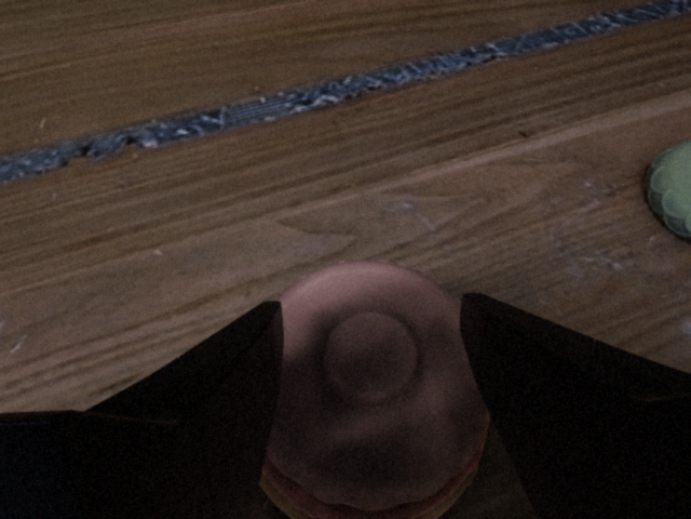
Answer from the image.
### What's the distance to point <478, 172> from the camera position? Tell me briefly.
Maybe 23.8 cm.

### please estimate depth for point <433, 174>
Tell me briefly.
Approximately 23.7 cm.

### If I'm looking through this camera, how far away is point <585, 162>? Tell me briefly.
It's roughly 24.3 cm from the lens.

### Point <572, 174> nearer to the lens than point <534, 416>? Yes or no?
no

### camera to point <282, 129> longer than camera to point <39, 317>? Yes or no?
yes

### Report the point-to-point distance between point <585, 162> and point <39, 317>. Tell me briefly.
Roughly 28.1 cm.

